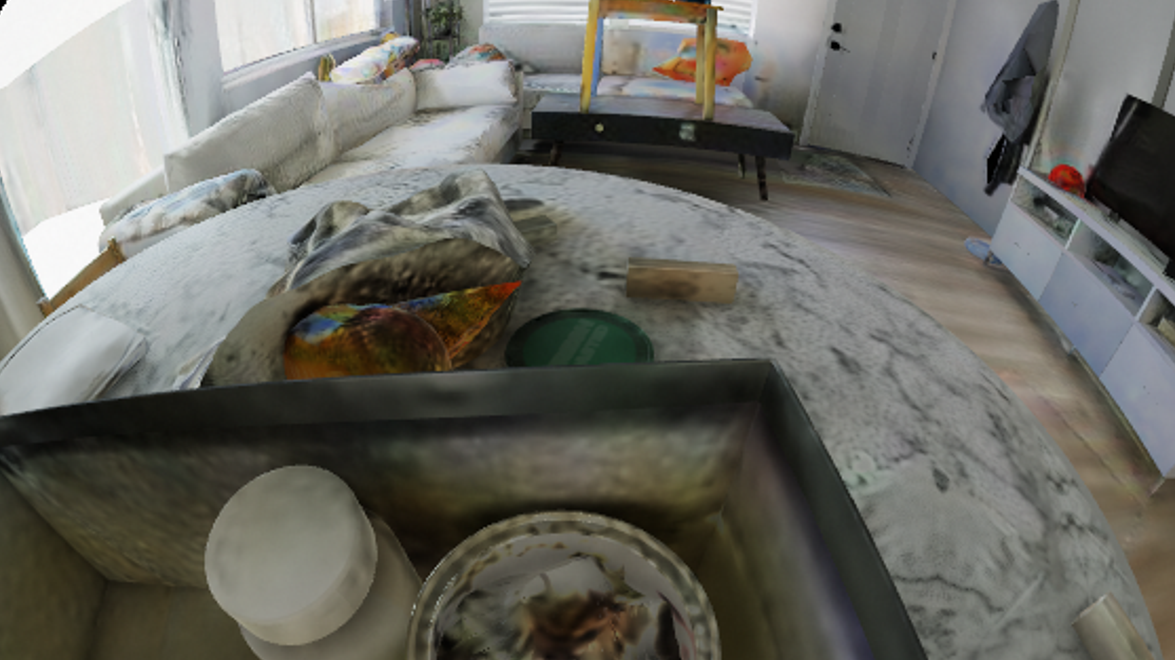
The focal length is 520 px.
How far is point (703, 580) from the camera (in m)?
0.199
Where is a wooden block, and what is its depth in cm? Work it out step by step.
Position in the image: (690, 275)
Edge pixels: (626, 277), (736, 283)
Size in pixels = sqrt((736 - 626)**2 + (283 - 277)**2) = 110 px
Real size ~ 7.6 cm
Distance = focal length * real size / size in pixels = 520 * 7.6 / 110 = 35.9 cm
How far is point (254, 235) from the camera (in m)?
0.414
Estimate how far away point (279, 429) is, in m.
0.116
